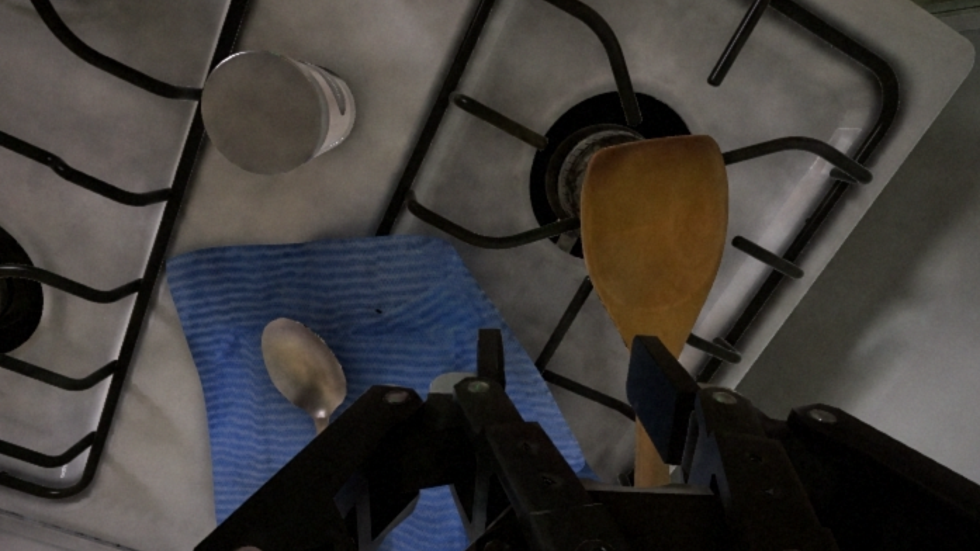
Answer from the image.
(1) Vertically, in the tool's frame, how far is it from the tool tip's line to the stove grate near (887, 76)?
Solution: 95 mm up
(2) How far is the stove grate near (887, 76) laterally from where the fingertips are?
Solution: 190 mm right
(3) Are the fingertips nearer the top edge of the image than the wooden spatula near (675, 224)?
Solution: no
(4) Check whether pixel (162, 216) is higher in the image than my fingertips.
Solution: yes
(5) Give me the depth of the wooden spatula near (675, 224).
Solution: around 261 mm
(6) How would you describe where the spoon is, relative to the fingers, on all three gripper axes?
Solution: 112 mm left, 54 mm down and 97 mm forward
